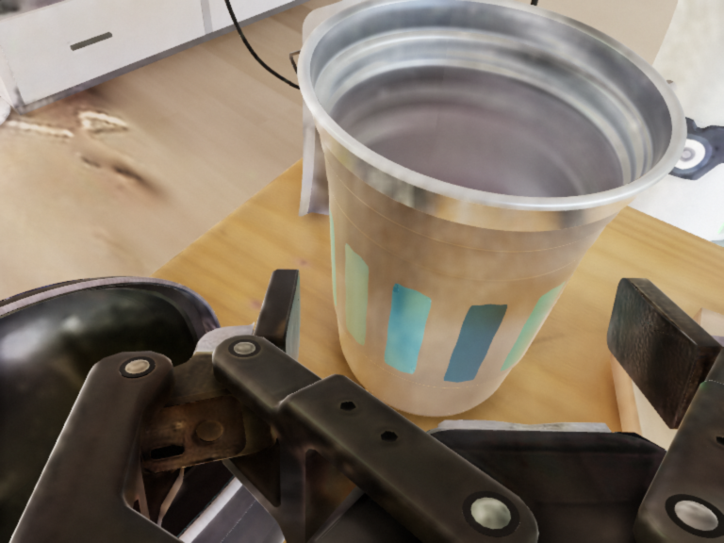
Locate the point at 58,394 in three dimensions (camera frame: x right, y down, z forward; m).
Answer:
(-0.098, 0.040, 0.191)

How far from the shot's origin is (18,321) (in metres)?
0.175

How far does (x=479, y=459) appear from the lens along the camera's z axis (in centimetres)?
9.0

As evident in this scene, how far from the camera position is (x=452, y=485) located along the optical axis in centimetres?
7.6

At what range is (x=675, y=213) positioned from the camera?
576mm

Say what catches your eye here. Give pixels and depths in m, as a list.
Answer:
- cup [432, 243]: 0.141 m

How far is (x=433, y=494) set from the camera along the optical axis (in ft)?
0.243

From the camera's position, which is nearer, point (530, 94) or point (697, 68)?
point (530, 94)

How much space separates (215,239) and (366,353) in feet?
0.368

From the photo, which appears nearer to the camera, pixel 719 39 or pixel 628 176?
pixel 628 176

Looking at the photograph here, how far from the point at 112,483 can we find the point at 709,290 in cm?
27.6

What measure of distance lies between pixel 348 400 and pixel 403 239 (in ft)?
0.205

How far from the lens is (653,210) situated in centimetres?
58.1

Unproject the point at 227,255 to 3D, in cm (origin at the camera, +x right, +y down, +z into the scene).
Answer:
(-6.2, -0.7, 26.9)

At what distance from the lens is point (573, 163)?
0.612 ft

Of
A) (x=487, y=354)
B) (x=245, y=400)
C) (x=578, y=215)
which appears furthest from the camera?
(x=487, y=354)

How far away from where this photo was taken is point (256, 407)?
0.328 feet

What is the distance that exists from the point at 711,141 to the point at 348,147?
0.505 m
